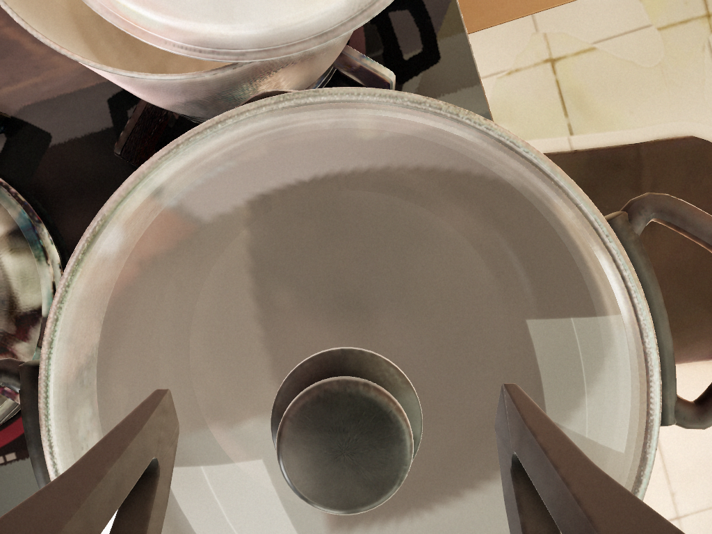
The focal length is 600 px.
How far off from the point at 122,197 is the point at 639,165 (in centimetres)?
125.2

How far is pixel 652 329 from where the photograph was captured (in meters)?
0.22

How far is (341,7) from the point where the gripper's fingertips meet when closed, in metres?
0.14

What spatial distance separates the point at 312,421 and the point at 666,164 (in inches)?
50.95

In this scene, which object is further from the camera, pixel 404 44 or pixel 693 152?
pixel 693 152

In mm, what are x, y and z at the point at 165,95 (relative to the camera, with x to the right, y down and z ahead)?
(-82, -73, 256)

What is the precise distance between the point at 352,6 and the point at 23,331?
11.63 inches

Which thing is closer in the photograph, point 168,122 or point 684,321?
point 168,122

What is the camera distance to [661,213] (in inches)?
9.02

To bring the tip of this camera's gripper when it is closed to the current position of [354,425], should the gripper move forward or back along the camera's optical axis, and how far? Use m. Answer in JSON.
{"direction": "forward", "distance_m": 0.035}

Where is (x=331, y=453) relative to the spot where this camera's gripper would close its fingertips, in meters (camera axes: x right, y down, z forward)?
(-0.002, 0.022, 0.035)

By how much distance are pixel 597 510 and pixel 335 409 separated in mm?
94

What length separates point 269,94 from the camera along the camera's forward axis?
0.728 ft

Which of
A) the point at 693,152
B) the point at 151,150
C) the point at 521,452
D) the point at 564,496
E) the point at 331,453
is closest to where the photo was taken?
the point at 564,496

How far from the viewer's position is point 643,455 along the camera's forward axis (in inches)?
8.71

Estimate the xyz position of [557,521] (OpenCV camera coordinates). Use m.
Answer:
(0.033, 0.042, 0.099)

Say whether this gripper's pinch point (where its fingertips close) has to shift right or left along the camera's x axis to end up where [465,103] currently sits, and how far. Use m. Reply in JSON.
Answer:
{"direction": "right", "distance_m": 0.073}

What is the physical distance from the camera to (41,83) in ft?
1.23

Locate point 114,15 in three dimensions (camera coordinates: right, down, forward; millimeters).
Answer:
(-88, -92, 219)

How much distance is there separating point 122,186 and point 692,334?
4.359 feet

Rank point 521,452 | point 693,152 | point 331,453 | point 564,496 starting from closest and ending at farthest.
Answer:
point 564,496 → point 521,452 → point 331,453 → point 693,152

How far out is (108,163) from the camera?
1.235 feet

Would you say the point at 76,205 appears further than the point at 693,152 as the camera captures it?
No

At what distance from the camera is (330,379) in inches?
6.91

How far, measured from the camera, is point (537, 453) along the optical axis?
0.11 metres

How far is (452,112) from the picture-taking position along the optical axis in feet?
0.70

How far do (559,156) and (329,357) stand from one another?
117.3 centimetres
